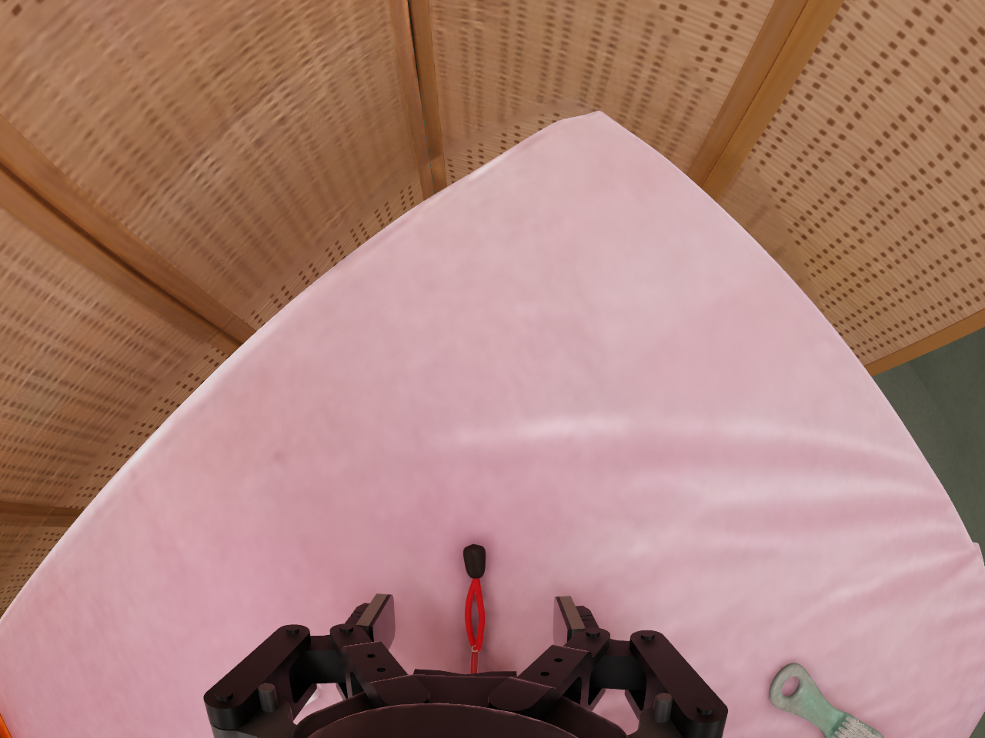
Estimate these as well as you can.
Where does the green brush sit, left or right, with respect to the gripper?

Right.

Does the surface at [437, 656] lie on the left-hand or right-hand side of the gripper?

Left.

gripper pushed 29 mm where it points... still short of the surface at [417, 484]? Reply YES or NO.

YES.

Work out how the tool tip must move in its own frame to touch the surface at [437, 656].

Left by 23 mm, down by 51 mm and forward by 52 mm.

